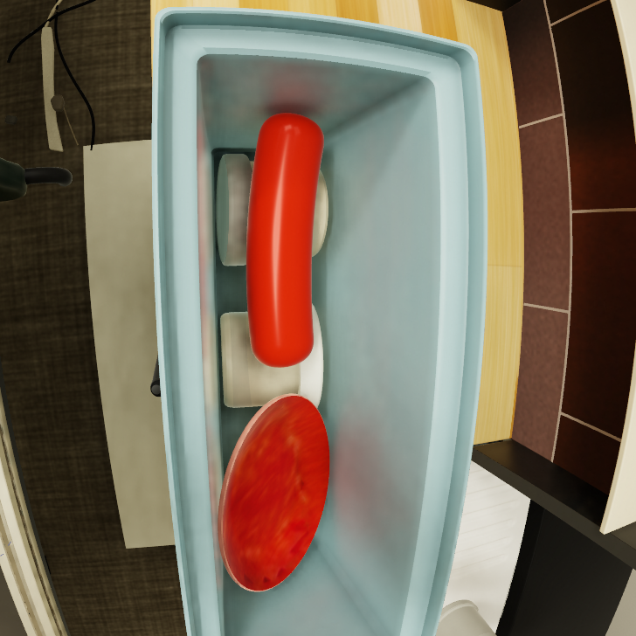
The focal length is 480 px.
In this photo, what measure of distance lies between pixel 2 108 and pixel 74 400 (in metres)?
0.669

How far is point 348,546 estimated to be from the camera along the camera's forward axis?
0.750ft

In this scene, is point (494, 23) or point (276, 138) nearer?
point (276, 138)

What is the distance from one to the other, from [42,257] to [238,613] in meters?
0.894

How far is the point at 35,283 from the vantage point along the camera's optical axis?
866 mm

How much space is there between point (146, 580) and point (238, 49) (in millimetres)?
1200

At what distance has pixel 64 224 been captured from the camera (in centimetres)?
87.2

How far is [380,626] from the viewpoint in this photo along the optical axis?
19.0 cm

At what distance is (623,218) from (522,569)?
0.978ft

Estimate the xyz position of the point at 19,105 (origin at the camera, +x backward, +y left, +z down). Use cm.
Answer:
(-81.2, 60.8, -48.3)

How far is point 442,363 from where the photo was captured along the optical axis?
0.161 m

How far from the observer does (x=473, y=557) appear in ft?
1.132

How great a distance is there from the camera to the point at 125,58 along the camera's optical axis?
2.848 ft

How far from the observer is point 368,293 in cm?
20.7

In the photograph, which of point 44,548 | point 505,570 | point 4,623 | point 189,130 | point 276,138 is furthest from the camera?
point 44,548

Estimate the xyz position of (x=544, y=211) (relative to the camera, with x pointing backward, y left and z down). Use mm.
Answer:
(-298, -155, -76)

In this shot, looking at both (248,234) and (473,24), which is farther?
(473,24)
